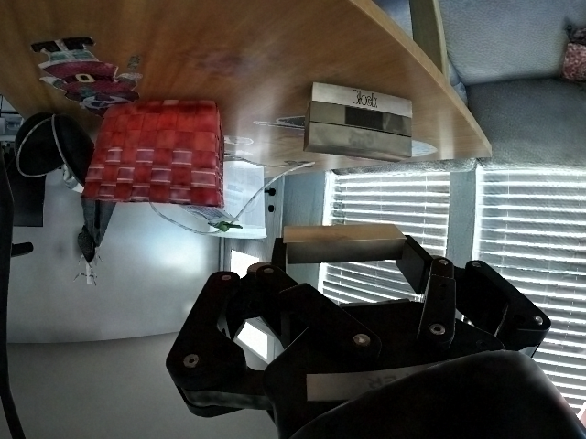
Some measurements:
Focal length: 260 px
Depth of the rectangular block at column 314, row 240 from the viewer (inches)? roughly 5.9 inches
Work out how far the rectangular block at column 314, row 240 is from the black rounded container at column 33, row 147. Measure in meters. roughly 0.353 meters
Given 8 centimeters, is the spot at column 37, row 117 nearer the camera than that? no
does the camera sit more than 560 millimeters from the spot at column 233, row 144 no
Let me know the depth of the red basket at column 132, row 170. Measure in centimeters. roughly 18.4 centimeters
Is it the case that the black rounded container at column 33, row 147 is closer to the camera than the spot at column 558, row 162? yes
